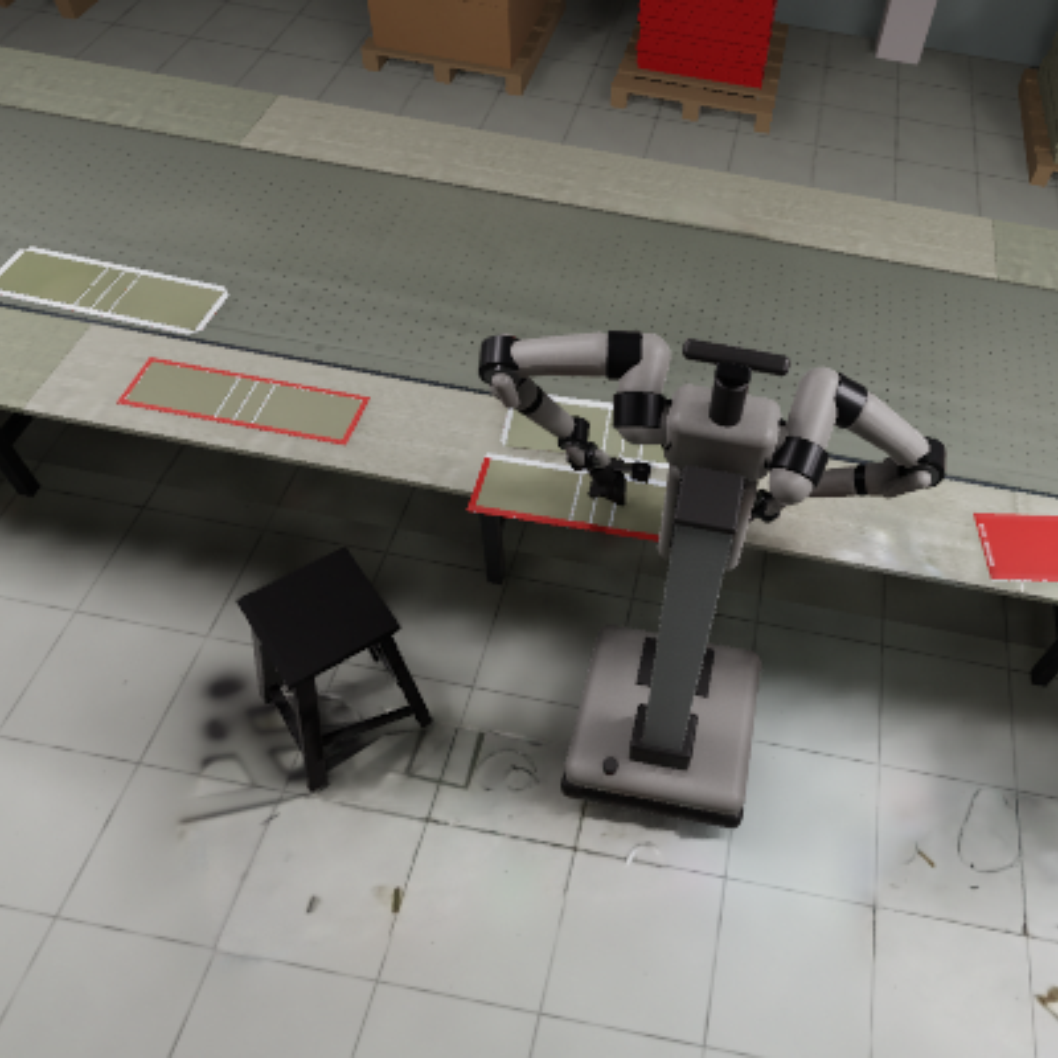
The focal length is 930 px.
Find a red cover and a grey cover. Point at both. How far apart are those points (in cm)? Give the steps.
Red cover: pixel (1048, 556), depth ≈ 216.2 cm
Grey cover: pixel (40, 279), depth ≈ 241.9 cm
Gap in the image plane ≈ 260.4 cm
Depth gap = 241.9 − 216.2 = 25.7 cm
Total distance = √(gap in the image plane² + depth gap²) = √(260.4² + 25.7²) = 261.7 cm
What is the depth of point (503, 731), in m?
2.648
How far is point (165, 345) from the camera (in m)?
2.322
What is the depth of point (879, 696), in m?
2.818
